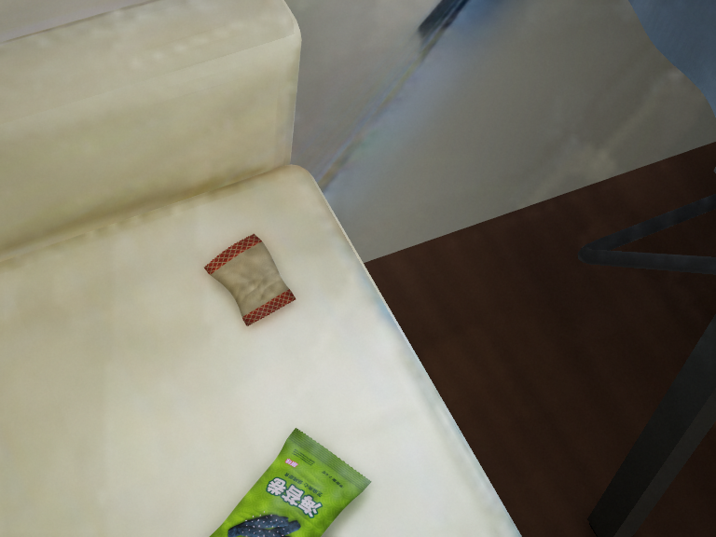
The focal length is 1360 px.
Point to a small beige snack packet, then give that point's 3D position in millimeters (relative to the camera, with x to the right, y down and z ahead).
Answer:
(260, 288), at (-89, 18, 1242)

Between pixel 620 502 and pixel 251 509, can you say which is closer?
pixel 251 509

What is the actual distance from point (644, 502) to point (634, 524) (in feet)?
0.246

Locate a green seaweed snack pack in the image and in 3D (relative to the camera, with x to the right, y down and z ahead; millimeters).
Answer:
(303, 501), at (-45, 192, 1127)

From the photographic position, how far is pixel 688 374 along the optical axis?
1342 mm

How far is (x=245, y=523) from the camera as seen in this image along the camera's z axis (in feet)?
3.646

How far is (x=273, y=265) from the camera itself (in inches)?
49.49

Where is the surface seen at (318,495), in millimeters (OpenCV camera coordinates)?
(-33, 188, 1131)

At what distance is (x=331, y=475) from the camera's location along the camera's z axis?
3.774 feet

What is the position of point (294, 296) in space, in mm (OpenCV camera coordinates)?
(-58, 25, 1248)

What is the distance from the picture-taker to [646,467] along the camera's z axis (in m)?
1.487

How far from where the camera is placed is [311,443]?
116.9 cm

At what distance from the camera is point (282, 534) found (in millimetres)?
1109

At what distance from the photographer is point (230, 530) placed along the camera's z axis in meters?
1.112

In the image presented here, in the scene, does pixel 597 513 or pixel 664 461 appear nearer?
pixel 664 461

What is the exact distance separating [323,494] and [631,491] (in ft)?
1.751

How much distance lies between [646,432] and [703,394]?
14.4cm

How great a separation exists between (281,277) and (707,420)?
472mm

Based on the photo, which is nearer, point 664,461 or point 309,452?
point 309,452
